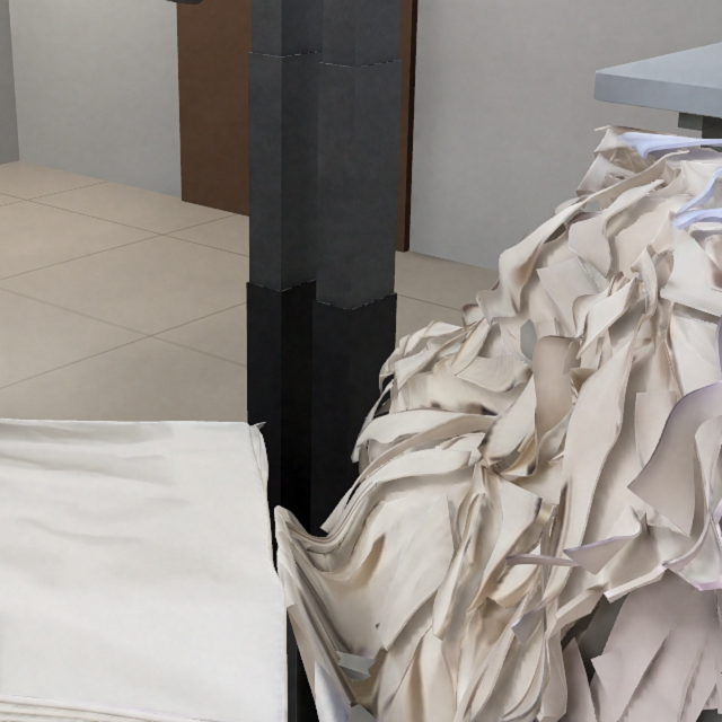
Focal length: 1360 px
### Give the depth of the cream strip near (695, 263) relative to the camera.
Roughly 0.651 m

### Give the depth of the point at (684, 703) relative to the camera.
Roughly 0.604 m

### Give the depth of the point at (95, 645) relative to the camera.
Roughly 0.694 m

